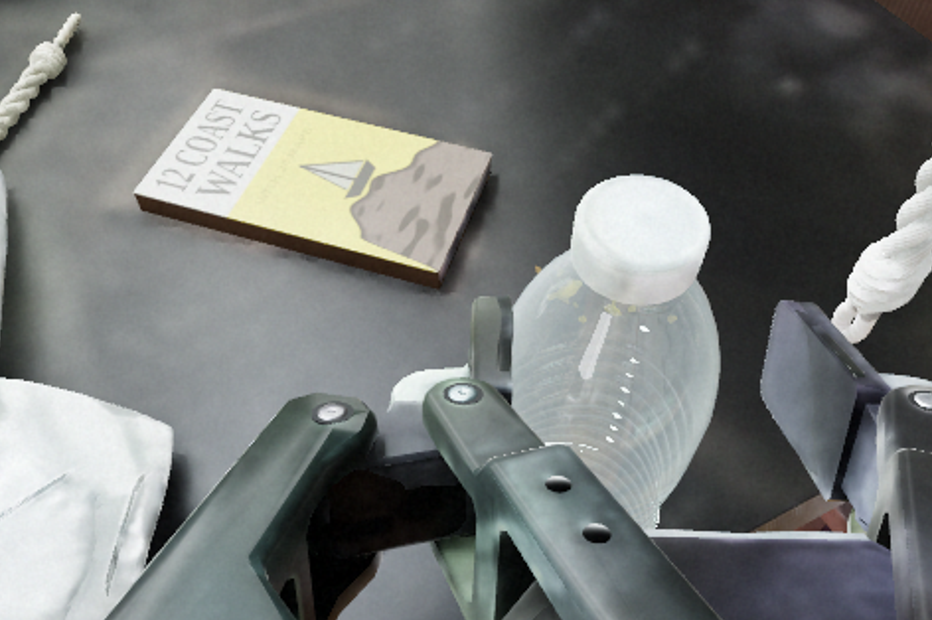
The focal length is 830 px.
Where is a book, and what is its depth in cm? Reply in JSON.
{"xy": [328, 184], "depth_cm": 44.8}
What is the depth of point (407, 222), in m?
0.433
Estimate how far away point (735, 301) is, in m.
0.424
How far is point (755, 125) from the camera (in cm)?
50.1
